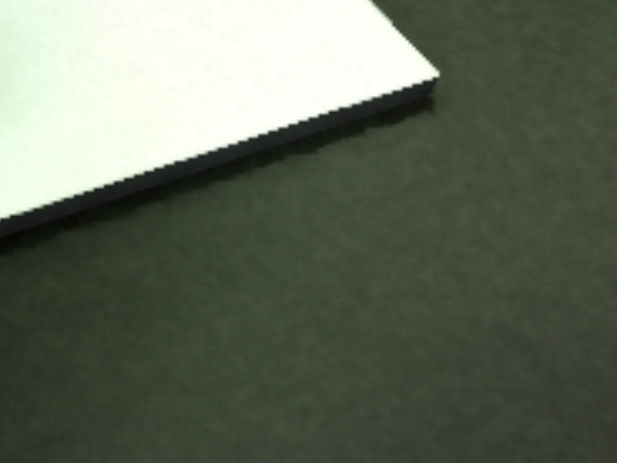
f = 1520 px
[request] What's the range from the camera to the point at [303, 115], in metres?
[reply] 0.35 m
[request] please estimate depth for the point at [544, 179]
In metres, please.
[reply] 0.36 m
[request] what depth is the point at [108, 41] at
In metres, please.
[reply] 0.36 m
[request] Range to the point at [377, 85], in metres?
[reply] 0.37 m
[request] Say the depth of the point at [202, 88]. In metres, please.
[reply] 0.35 m
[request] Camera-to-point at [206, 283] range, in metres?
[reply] 0.32 m
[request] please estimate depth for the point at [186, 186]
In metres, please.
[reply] 0.34 m
